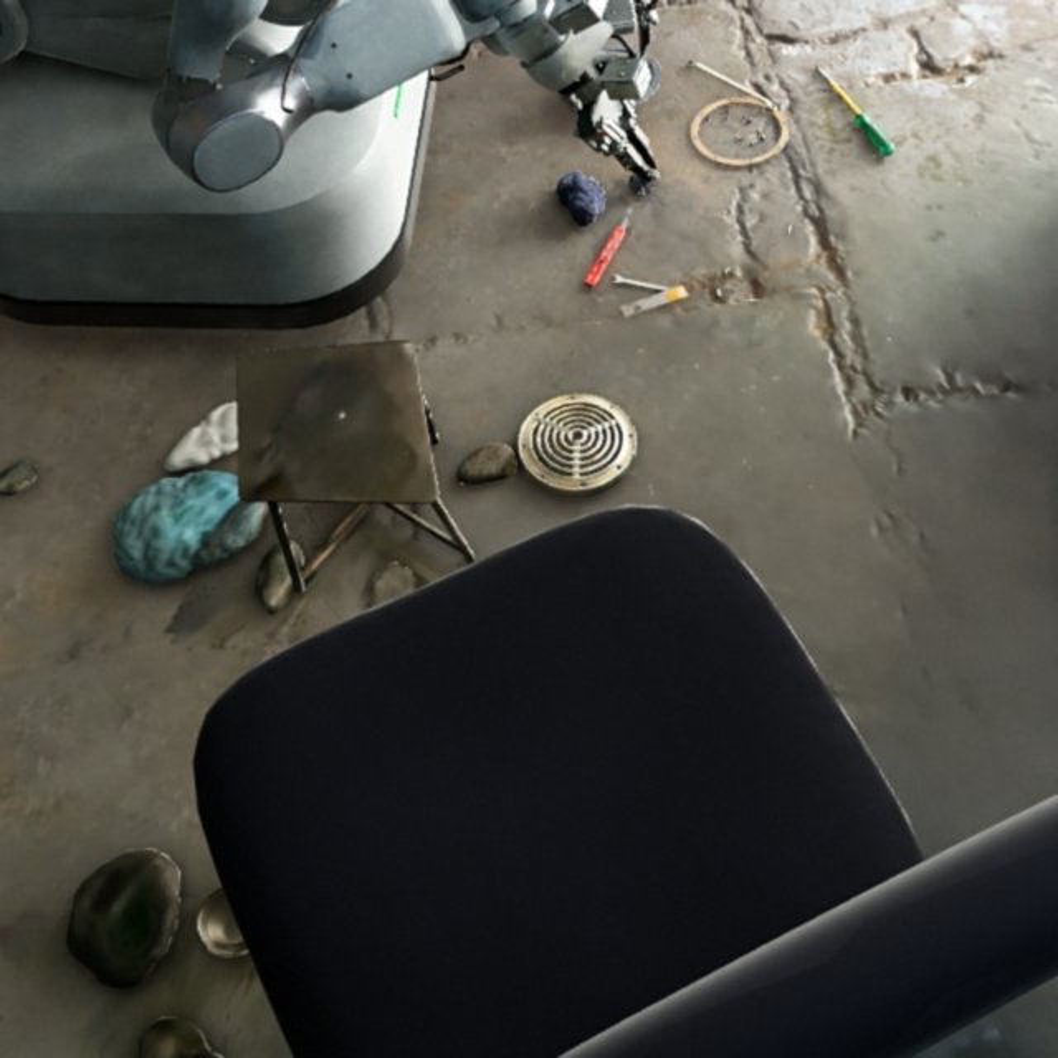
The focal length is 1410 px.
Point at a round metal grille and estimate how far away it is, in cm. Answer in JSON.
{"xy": [597, 486], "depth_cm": 170.3}
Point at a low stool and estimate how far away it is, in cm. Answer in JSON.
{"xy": [331, 438], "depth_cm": 157.3}
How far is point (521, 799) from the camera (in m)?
1.001
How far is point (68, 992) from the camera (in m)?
1.436
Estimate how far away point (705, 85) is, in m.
2.089
